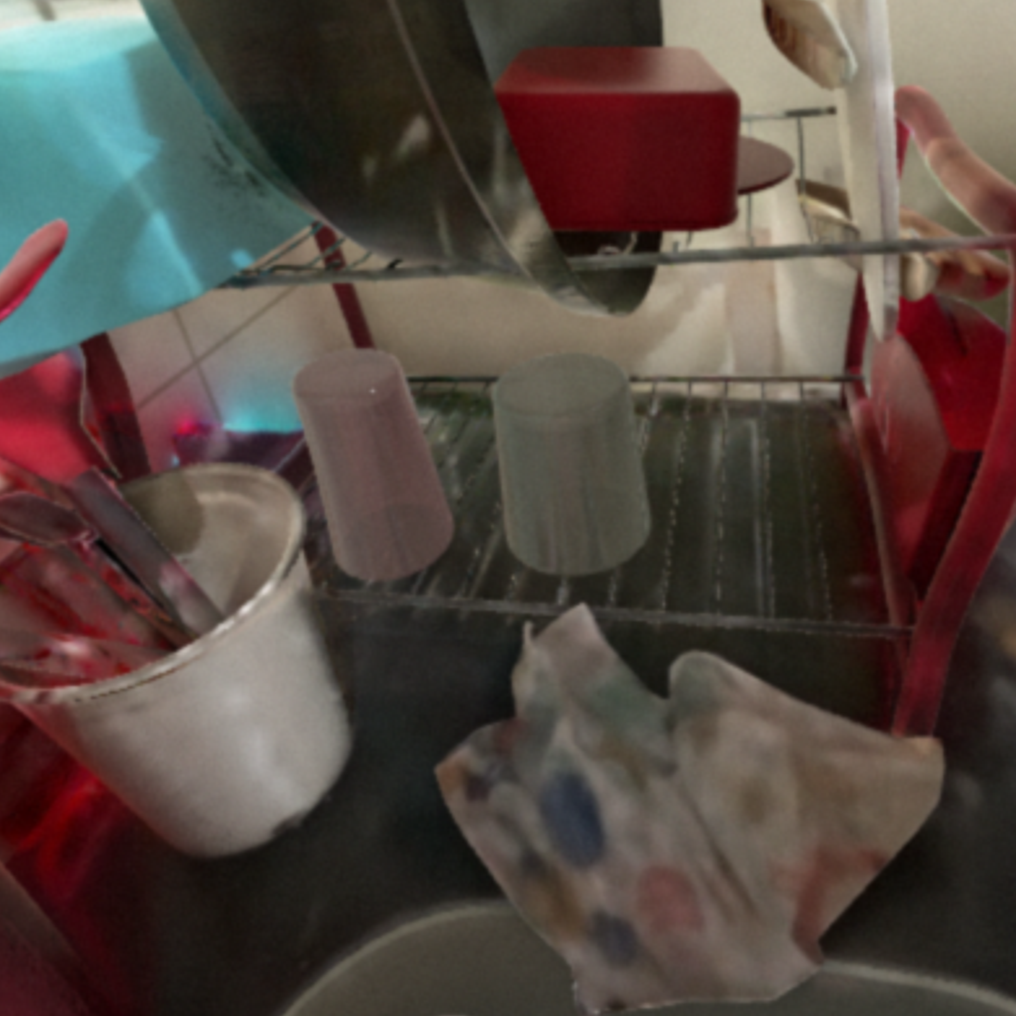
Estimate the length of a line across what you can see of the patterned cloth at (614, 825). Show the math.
Actual size ≈ 15.2 cm
Edge pixels: (444, 761), (842, 912)
Size in pixels = √((842 - 444)² + (912 - 761)²) = 426 px
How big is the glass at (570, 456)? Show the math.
Actual size ≈ 10.6 cm
Edge pixels: (560, 353), (582, 573)
Size in pixels = √((582 - 560)² + (573 - 353)²) = 221 px
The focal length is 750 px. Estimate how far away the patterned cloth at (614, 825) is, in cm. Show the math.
Distance from the camera = focal length · actual size / size in pixels = 750 · 15.2 / 426 = 26.8 cm
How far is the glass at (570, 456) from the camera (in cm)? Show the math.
Distance from the camera = focal length · actual size / size in pixels = 750 · 10.6 / 221 = 36.0 cm
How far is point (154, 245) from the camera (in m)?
0.247
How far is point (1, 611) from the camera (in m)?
0.267
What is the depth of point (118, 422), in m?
0.333
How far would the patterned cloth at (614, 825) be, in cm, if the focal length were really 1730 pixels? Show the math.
Distance from the camera = focal length · actual size / size in pixels = 1730 · 15.2 / 426 = 61.7 cm
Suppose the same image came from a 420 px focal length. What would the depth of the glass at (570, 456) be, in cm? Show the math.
Distance from the camera = focal length · actual size / size in pixels = 420 · 10.6 / 221 = 20.1 cm
